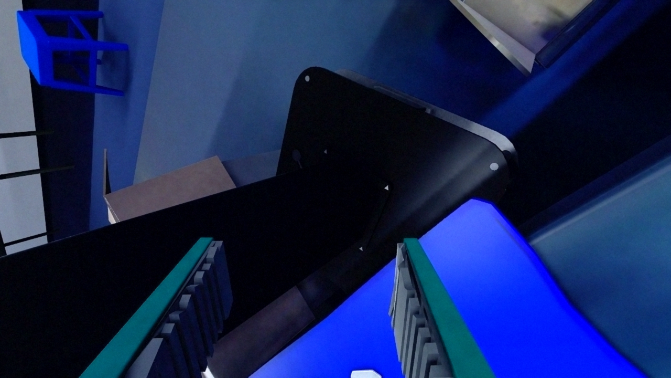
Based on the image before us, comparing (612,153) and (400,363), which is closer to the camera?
(400,363)

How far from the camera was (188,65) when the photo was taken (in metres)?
1.567

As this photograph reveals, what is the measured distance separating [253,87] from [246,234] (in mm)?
1086

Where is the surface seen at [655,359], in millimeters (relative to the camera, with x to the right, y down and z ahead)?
(142, 76, 136)

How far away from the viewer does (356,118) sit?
61.2cm

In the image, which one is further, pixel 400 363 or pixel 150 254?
pixel 150 254

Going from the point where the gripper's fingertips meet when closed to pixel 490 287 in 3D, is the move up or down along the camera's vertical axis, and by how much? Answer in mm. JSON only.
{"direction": "down", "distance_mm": 28}

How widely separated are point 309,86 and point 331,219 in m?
0.326

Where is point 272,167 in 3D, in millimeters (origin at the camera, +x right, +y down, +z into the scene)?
(-233, -78, 1130)

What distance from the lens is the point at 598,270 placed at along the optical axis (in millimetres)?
140

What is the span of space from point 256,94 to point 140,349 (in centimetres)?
137.5

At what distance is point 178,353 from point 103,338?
0.257 metres

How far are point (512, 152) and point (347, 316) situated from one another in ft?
1.554

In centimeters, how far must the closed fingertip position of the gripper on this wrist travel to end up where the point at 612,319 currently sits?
14.8

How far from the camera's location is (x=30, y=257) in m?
0.283

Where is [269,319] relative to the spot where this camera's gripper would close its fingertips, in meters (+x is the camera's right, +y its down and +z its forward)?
(-0.163, 0.312, 0.697)

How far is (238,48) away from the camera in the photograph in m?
1.321

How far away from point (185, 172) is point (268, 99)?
1.806 feet

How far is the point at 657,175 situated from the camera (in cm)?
12.1

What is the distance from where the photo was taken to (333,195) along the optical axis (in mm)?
531

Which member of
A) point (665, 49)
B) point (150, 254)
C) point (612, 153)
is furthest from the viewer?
point (612, 153)

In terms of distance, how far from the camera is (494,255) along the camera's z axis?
0.162 meters

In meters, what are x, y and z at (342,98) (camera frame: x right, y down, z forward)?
(0.013, -0.183, 0.619)

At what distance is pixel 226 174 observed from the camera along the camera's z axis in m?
0.931

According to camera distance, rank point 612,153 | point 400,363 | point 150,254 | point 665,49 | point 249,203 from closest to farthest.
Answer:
point 400,363, point 150,254, point 249,203, point 665,49, point 612,153

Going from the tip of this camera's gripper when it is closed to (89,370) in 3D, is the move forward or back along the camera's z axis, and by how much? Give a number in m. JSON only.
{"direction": "back", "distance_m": 0.044}
